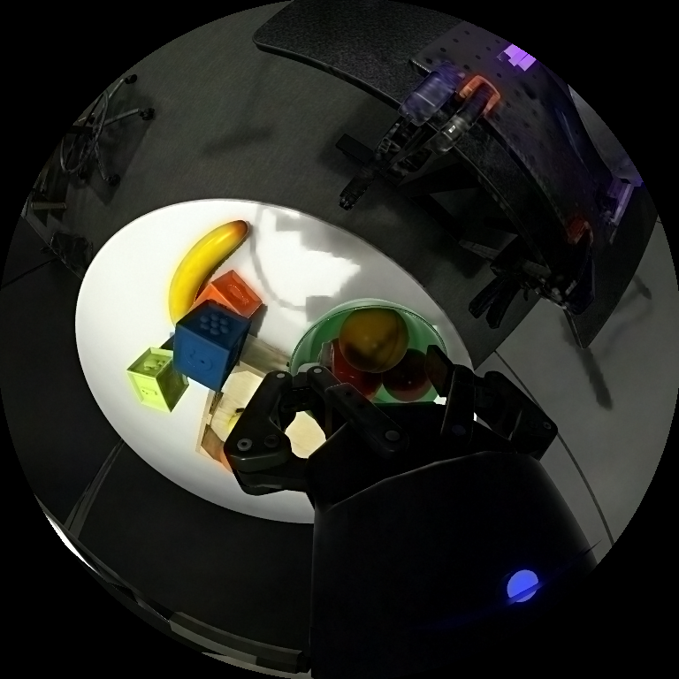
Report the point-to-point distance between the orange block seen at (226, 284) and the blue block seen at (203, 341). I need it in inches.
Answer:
3.4in
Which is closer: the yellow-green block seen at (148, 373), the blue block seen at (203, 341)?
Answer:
the blue block
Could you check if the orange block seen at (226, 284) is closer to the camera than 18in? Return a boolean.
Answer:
true
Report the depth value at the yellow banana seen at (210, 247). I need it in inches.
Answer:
7.9in
